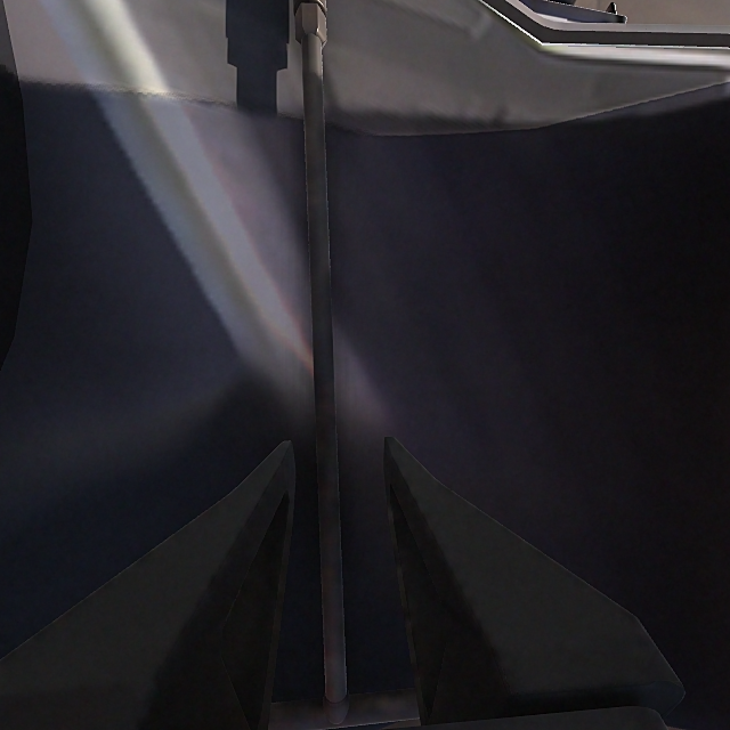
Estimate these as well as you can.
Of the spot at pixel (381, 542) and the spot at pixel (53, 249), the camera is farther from the spot at pixel (381, 542).
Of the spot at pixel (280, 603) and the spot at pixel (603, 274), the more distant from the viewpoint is the spot at pixel (603, 274).
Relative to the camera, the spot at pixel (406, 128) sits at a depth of 15.5 cm.
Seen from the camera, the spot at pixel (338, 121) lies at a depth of 14.7 cm.
